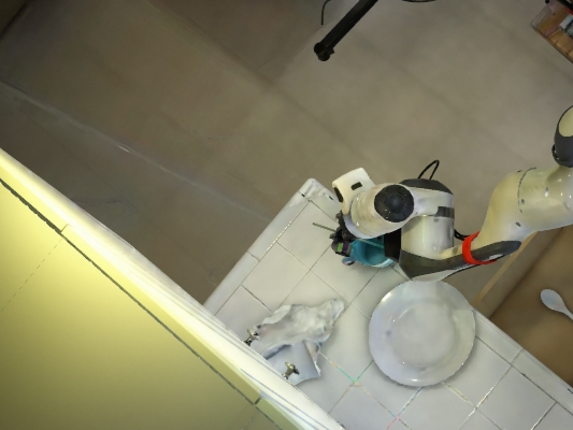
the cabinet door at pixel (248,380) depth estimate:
10.1 ft
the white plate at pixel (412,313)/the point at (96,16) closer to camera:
The white plate at pixel (412,313)
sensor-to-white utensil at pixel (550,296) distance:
15.1 ft
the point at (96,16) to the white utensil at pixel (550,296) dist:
6.0 ft
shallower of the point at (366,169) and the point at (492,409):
The point at (492,409)
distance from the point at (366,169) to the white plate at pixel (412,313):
3.9 ft
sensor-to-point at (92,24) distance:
19.6 ft
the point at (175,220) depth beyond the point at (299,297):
3.8 ft
